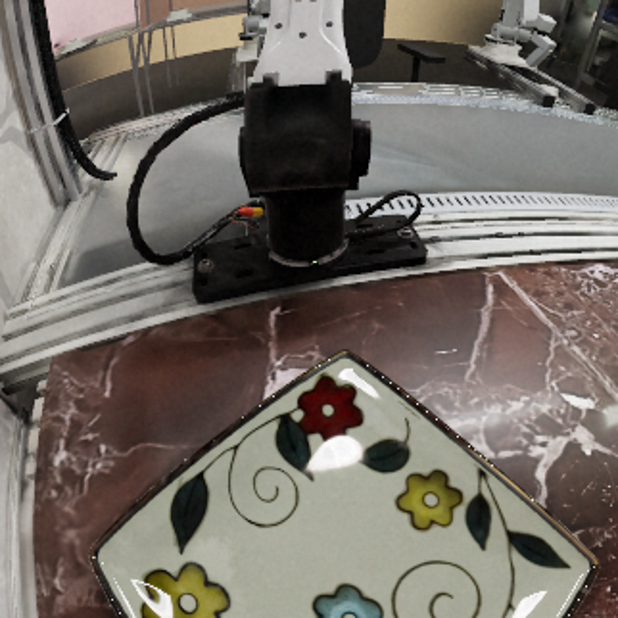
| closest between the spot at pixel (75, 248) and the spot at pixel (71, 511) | The spot at pixel (71, 511). |
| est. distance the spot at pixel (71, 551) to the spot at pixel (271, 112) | 29 centimetres. |
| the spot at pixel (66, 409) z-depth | 29 centimetres. |
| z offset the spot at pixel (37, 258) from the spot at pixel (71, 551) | 23 centimetres. |
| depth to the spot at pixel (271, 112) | 25 centimetres. |
